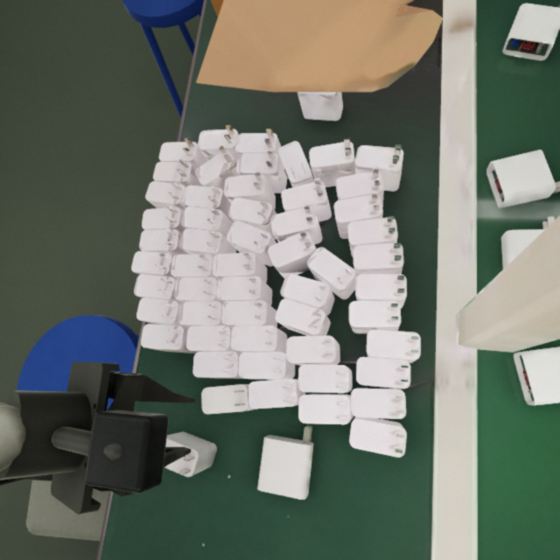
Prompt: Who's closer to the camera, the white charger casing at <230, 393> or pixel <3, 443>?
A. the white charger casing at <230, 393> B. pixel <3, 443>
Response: B.

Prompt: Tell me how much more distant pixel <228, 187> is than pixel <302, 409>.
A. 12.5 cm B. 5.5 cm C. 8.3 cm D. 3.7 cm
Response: C.

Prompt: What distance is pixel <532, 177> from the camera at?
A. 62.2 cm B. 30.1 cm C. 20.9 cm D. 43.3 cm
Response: D.

